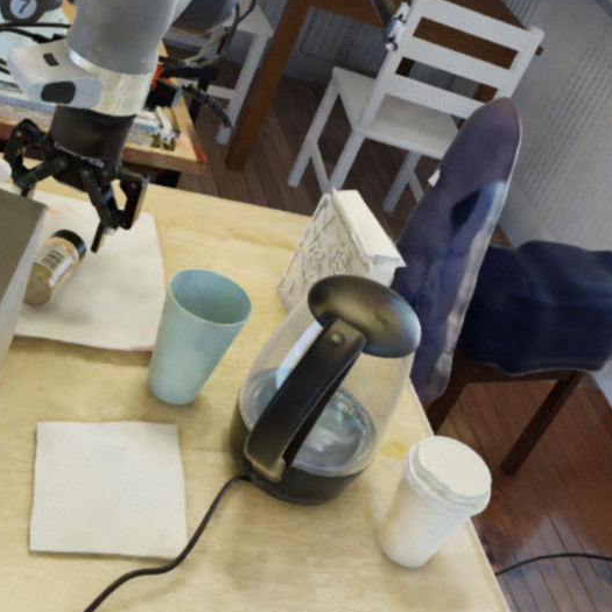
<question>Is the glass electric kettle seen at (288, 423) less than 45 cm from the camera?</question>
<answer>no</answer>
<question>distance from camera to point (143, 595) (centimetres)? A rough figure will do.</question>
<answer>about 90 cm</answer>
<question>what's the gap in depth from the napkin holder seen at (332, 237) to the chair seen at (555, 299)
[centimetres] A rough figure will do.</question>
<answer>about 95 cm</answer>
